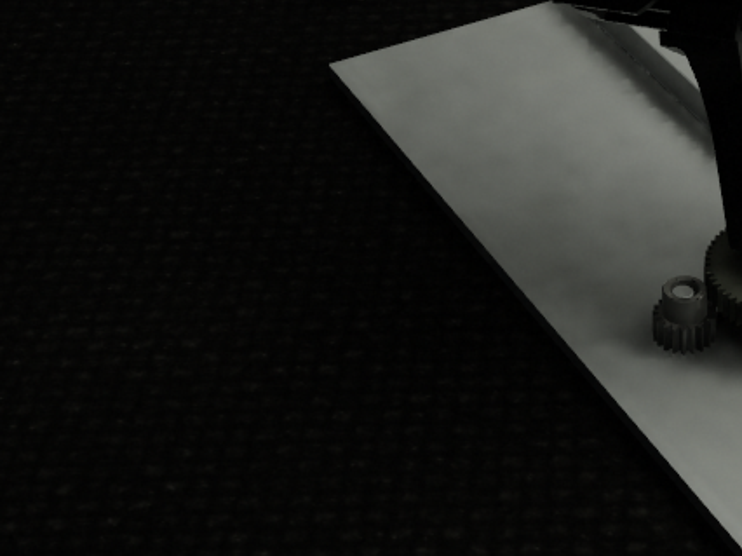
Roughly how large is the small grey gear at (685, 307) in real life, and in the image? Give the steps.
Actual size ≈ 2.7 cm
Edge pixels: (685, 275), (685, 353)
Size in the image = 353 - 275 = 78 px
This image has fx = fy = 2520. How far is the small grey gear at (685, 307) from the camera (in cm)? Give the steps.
Distance = focal length · actual size / size in the image = 2520 · 2.7 / 78 = 87.2 cm
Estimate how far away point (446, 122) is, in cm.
100.2
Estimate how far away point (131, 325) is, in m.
0.910
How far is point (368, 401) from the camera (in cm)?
86.9
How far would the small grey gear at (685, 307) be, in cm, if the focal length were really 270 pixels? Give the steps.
Distance = focal length · actual size / size in the image = 270 · 2.7 / 78 = 9.3 cm
